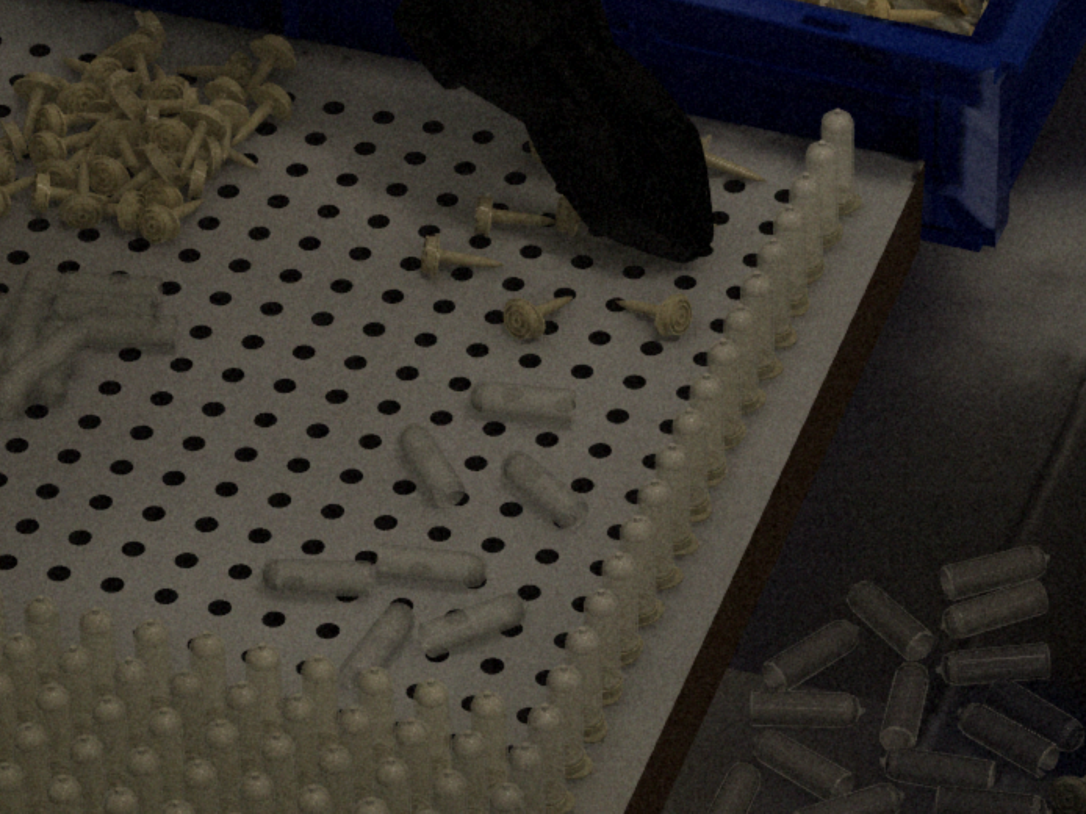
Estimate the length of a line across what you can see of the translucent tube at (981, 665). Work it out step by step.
True span ≈ 4.9 cm
Edges: (935, 669), (1049, 660)
Span in the image = √((1049 - 935)² + (669 - 660)²) = 114 px
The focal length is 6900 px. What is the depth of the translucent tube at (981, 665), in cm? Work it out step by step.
Depth = focal length × true span / span in the image = 6900 × 4.9 / 114 = 296.6 cm
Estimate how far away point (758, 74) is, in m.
3.19
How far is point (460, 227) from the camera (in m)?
3.13
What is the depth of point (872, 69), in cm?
318.7
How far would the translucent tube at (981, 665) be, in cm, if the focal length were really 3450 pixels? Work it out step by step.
Depth = focal length × true span / span in the image = 3450 × 4.9 / 114 = 148.3 cm
